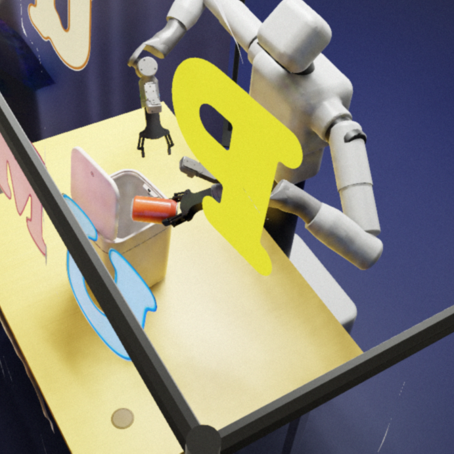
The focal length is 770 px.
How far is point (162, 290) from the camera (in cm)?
224.4
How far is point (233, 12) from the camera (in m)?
2.259
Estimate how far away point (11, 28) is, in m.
2.673
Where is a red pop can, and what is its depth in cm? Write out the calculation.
Pixel: (148, 206)
Edge pixels: (130, 207), (177, 212)
Span in the image = √((177 - 130)² + (212 - 207)²) = 47 px
True span ≈ 11.6 cm
Distance from the camera = focal length · true span / span in the image = 770 · 11.6 / 47 = 190.0 cm
